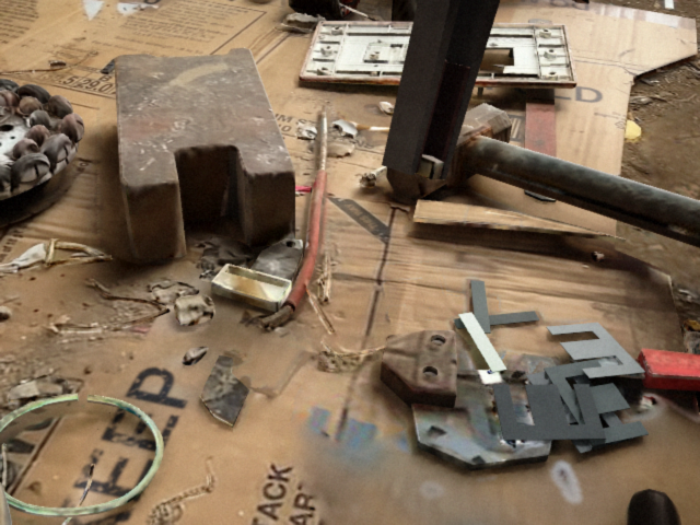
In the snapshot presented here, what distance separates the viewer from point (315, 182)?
0.557 m

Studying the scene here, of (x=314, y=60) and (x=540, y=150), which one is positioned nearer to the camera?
(x=540, y=150)

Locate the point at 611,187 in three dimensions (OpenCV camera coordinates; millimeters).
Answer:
(166, -47, 498)

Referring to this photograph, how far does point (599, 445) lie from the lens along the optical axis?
38.2cm

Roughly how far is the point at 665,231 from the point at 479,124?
0.158 metres

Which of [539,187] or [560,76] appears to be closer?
[539,187]

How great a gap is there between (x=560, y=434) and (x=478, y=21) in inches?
7.94

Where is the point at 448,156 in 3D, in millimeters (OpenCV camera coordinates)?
(48, -51, 384)

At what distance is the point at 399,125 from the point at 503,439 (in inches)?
6.24

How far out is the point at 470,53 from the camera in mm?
375

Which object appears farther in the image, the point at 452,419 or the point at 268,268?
the point at 268,268

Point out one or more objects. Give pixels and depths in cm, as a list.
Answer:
- thin red rod (314, 213): 52.3 cm
- rusty metal block (217, 140): 50.0 cm
- white plastic plate (376, 63): 71.7 cm

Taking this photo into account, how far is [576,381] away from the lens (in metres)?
0.412

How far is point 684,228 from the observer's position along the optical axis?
0.472 meters

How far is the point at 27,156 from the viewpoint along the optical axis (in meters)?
0.493

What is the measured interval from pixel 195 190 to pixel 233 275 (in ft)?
0.251

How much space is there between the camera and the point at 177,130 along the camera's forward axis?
50.9 cm

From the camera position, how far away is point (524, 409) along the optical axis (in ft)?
1.296
